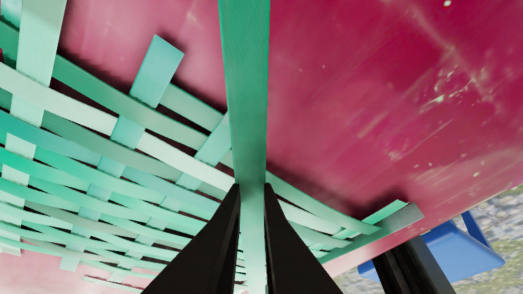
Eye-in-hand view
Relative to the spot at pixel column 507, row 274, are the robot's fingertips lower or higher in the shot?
higher
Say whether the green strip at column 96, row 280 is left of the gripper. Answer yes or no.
yes
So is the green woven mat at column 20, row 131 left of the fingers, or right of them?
left
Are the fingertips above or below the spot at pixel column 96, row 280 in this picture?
above
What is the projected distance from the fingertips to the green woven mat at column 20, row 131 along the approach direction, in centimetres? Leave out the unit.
3.3
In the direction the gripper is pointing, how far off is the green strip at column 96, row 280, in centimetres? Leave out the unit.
3.8
